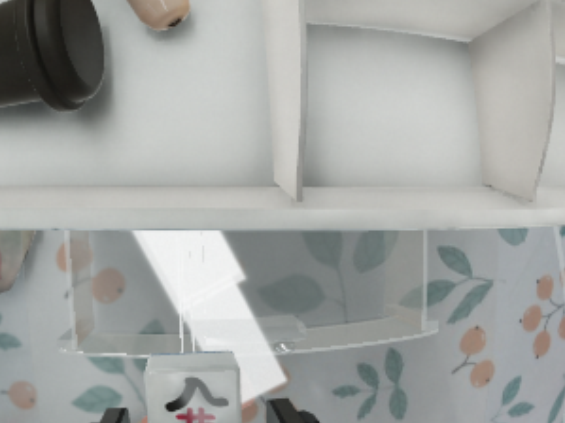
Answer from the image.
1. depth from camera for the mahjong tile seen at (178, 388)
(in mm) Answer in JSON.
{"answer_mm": 146}
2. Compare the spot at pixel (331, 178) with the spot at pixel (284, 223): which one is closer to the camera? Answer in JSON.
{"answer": "spot at pixel (284, 223)"}
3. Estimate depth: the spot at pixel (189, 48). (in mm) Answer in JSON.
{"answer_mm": 108}
